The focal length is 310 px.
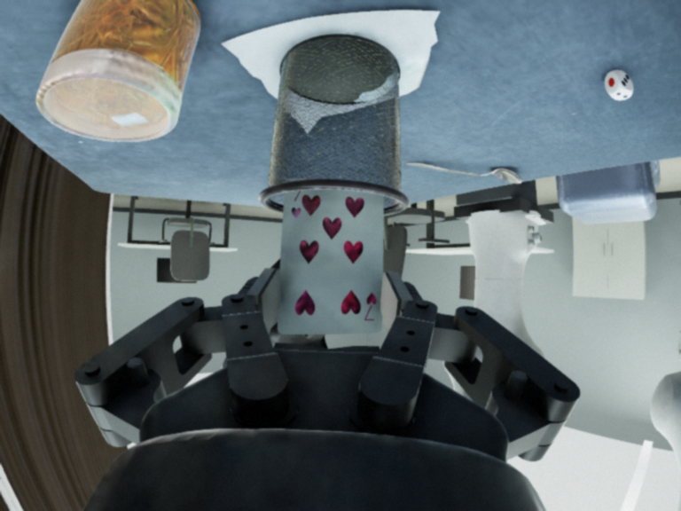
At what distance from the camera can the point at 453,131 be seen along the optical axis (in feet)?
0.907

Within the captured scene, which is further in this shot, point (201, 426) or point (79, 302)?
point (79, 302)

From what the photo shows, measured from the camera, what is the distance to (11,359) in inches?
15.25

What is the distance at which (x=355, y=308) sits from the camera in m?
0.158

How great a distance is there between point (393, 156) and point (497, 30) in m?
0.103

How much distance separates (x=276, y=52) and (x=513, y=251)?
1.870 feet

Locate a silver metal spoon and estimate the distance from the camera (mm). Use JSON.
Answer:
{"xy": [500, 174], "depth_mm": 381}

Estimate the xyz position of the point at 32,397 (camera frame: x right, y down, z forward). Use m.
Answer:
(-0.781, 0.359, 0.431)

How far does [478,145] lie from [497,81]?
0.129 meters

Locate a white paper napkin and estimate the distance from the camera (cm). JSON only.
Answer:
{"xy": [393, 32], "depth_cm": 14.1}

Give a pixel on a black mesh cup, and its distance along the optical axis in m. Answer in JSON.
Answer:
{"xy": [362, 145], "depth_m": 0.145}

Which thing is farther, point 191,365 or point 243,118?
point 243,118

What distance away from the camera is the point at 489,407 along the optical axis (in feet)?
0.236

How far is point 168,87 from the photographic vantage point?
10.9 cm

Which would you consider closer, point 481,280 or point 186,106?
point 186,106

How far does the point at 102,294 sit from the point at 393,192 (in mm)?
1041

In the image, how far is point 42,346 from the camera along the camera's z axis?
50.3cm

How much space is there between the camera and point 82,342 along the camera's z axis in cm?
66.9

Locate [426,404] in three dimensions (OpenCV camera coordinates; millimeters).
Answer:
(19, 34, 62)

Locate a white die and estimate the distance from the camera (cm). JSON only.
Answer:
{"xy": [622, 89], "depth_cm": 12.0}

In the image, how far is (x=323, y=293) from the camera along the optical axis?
160 millimetres
